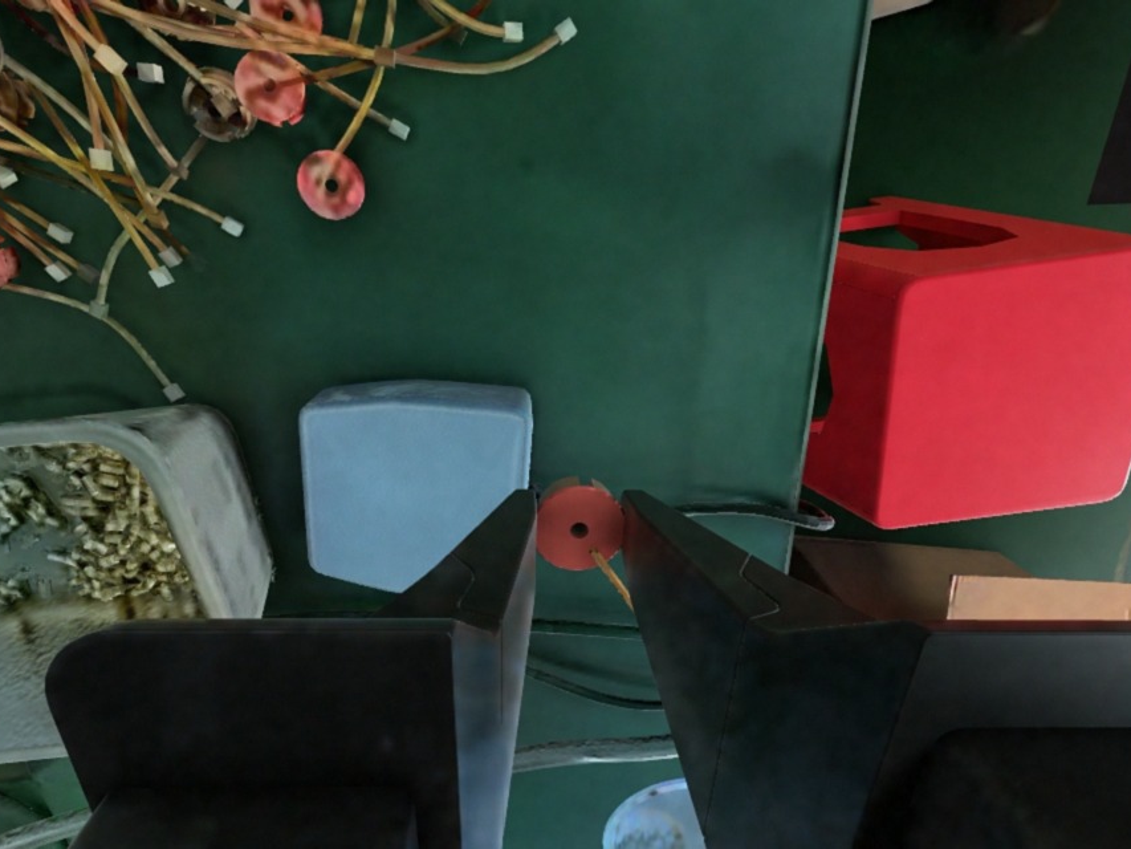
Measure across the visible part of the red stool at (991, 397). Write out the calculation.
Physical span: about 33.1 cm
Opposite edges: (973, 518), (1020, 216)
Span in pixels = sqrt((1020 - 973)^2 + (518 - 216)^2) = 306 px
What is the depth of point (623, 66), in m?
0.170
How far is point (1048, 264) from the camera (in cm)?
45.1
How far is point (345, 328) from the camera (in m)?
0.197
